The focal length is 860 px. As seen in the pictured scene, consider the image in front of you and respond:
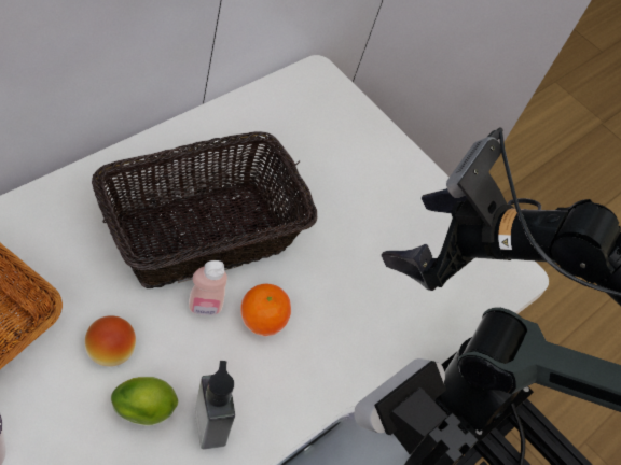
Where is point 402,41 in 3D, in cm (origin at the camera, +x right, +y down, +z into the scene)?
(18.7, -38.8, 175.4)

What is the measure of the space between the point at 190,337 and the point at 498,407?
43.6 centimetres

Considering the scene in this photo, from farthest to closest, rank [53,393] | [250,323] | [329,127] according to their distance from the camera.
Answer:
[329,127] → [250,323] → [53,393]

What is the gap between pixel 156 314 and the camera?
1.242m

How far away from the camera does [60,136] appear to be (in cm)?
131.9

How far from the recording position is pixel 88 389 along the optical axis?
1158mm

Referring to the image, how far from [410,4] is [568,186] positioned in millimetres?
1135

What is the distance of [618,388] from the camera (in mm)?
1019

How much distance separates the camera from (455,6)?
169.2 cm

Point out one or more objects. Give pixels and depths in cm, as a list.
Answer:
- orange fruit [271,305]: 121.5 cm
- green fruit [134,393]: 109.9 cm
- pink bottle [210,293]: 120.2 cm
- dark brown wicker basket [281,236]: 124.2 cm
- dark pump bottle [215,420]: 106.3 cm

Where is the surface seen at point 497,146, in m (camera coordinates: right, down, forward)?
(0.212, -0.097, 0.984)

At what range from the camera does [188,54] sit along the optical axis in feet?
4.472

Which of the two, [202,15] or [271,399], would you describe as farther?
[202,15]

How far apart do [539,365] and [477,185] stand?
0.258 m

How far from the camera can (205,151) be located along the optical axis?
51.70 inches

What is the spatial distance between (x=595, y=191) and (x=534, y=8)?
3.408 feet

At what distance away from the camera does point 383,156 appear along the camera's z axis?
4.932ft

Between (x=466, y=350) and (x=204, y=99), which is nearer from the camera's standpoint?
(x=466, y=350)
